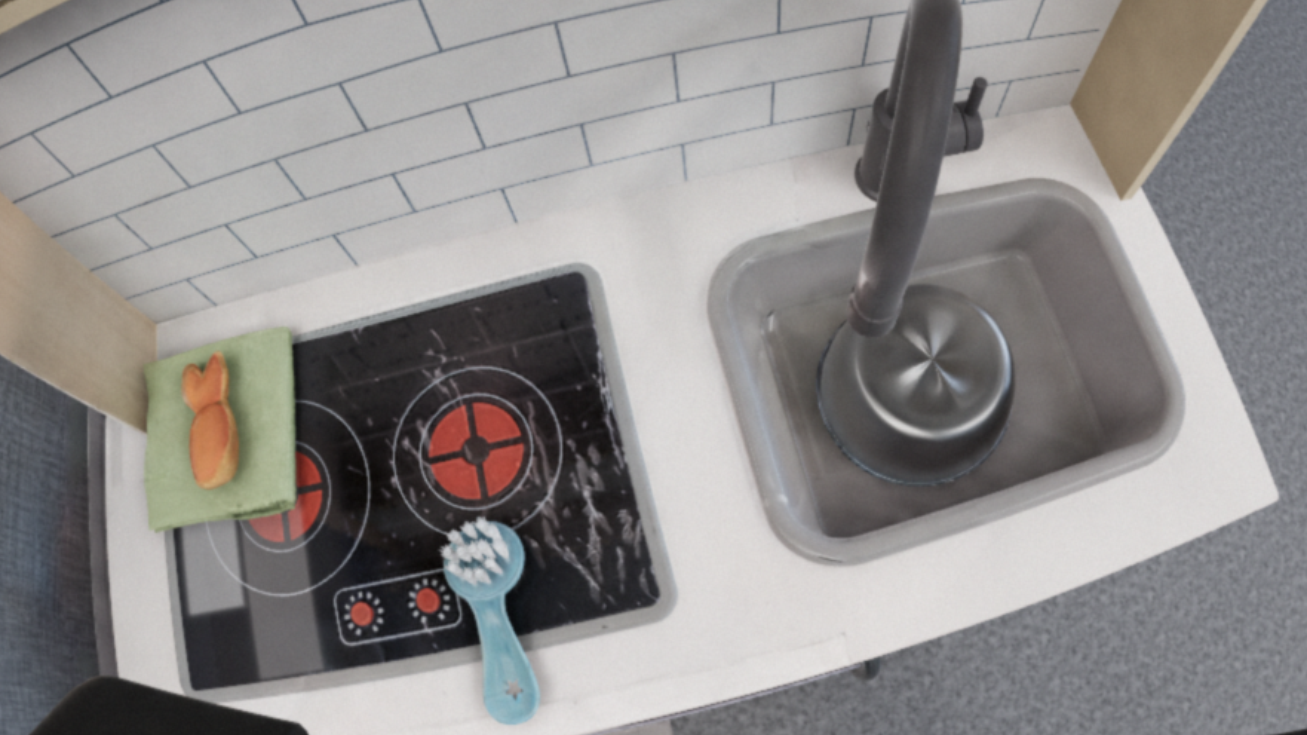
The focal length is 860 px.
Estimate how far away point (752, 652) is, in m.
0.386
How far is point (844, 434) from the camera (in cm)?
48.0
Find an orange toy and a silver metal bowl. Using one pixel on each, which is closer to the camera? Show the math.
Orange toy: at (209, 431), depth ≈ 38.5 cm
Silver metal bowl: at (948, 400), depth ≈ 45.4 cm
Compare the depths: 38.5 < 45.4
Closer: orange toy
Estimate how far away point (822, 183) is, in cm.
49.0
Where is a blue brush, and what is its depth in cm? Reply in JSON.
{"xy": [485, 569], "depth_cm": 37.7}
